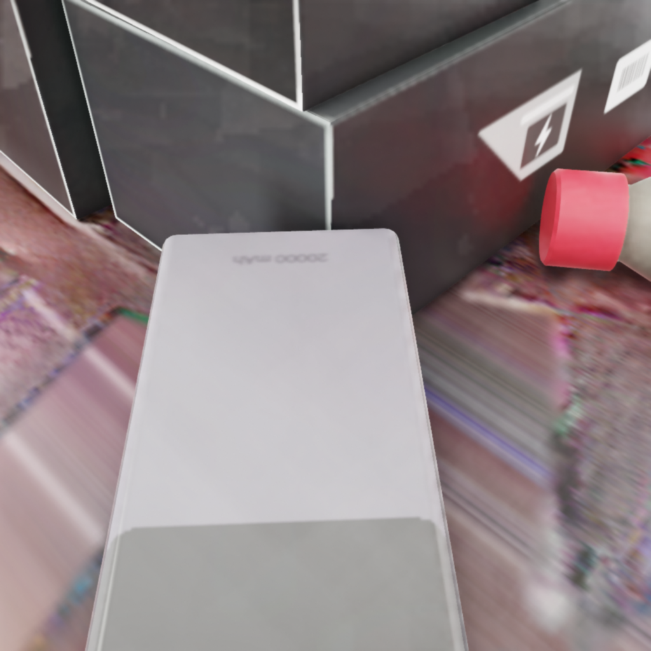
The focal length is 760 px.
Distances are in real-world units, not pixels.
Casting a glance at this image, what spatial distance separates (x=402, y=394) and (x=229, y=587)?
0.04 metres

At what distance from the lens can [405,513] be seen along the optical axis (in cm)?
11.4

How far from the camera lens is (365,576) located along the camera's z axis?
106mm

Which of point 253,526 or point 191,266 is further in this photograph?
point 191,266

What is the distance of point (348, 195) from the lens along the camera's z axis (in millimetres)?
165

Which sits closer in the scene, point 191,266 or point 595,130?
point 191,266

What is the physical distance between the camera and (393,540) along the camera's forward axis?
0.362ft

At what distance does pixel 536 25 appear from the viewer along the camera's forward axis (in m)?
0.19

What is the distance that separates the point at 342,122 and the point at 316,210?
2.3 cm

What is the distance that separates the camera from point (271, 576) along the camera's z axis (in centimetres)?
10.6

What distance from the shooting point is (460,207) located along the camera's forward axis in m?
0.20

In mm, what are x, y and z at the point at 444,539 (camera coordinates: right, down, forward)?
(17, 31, 111)

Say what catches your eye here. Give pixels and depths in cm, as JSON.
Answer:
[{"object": "small bottle", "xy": [592, 231], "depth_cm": 20.8}]

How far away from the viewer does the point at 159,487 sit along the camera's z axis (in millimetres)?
117

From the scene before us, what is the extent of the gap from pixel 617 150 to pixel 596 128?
2.8 centimetres

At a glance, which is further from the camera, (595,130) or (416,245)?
(595,130)

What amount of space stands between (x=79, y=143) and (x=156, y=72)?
62 millimetres

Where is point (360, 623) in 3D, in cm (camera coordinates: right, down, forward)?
(0.5, 4.0, 10.2)
